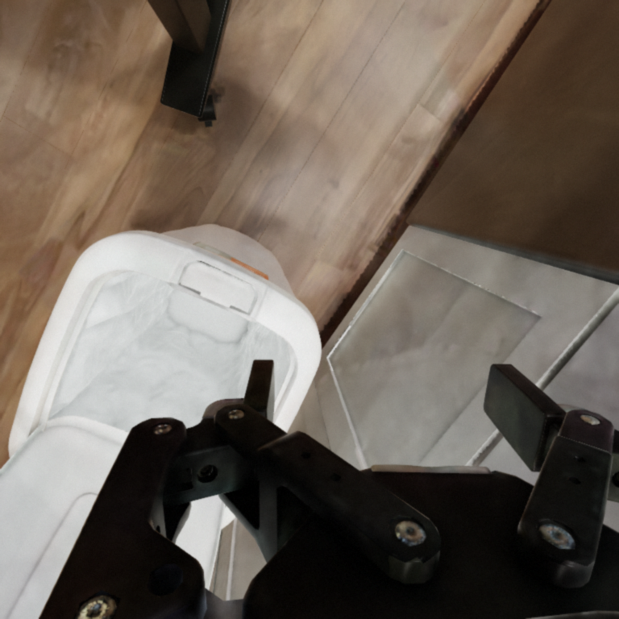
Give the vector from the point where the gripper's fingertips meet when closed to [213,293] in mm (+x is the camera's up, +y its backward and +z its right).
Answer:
(45, -289, -140)

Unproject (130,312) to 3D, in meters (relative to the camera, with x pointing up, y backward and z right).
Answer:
(-0.005, -0.704, -0.315)

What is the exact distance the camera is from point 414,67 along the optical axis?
936 mm

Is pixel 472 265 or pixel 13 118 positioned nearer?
pixel 472 265

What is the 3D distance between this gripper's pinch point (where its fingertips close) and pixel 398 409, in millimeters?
457

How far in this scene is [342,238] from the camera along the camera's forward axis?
1.038m

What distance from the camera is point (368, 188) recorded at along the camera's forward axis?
1007 millimetres

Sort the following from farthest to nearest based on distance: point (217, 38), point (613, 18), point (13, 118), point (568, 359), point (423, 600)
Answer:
1. point (13, 118)
2. point (217, 38)
3. point (613, 18)
4. point (568, 359)
5. point (423, 600)

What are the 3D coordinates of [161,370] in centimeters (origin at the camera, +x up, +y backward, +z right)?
(-12.6, -82.7, -30.5)

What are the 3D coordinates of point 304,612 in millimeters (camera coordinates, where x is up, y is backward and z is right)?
(-48, -64, -1)

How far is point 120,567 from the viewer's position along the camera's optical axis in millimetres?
68

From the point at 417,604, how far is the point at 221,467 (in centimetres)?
6.2

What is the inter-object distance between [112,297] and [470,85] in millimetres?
934

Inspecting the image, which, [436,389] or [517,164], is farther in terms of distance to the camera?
[517,164]

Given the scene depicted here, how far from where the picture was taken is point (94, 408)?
2.104 feet

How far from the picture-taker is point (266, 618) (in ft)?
0.206

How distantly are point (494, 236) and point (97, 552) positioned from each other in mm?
628

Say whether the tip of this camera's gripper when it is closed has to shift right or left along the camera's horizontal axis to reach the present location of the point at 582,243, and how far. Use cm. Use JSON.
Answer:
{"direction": "right", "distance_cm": 27.1}

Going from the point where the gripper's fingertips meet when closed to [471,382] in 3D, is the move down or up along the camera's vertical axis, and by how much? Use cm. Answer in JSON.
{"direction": "down", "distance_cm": 6.3}

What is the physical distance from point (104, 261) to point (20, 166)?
0.697m

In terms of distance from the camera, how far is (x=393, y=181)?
39.71 inches

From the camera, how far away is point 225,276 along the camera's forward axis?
46.5cm

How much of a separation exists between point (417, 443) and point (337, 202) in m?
0.664

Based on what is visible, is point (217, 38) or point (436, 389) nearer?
point (436, 389)

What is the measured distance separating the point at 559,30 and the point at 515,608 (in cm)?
98.5

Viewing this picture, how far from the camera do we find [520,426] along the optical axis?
0.446 ft

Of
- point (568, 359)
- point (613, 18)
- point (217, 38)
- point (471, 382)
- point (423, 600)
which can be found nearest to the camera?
point (423, 600)
